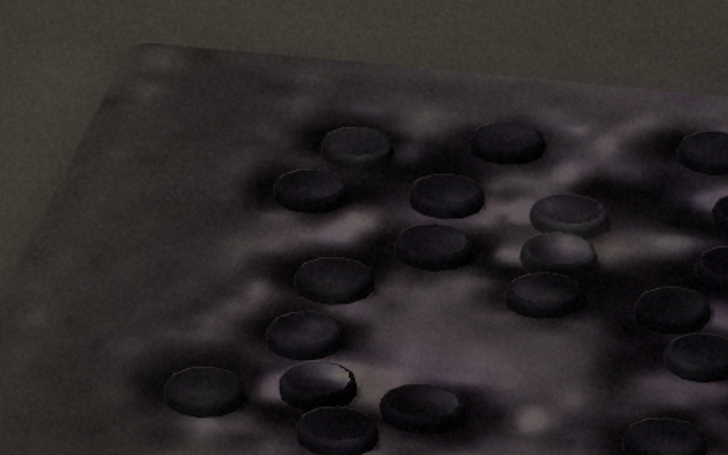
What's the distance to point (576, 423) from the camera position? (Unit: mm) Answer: About 540 millimetres from the camera.
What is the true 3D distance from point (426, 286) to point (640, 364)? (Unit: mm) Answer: About 31 millimetres.
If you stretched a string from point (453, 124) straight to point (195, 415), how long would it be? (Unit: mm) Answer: Somewhere around 84 millimetres.
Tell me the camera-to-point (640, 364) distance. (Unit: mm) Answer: I'd say 553 millimetres.
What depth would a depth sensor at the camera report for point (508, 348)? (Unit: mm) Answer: I'd say 556 millimetres.
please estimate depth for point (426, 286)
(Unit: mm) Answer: 569 millimetres from the camera.
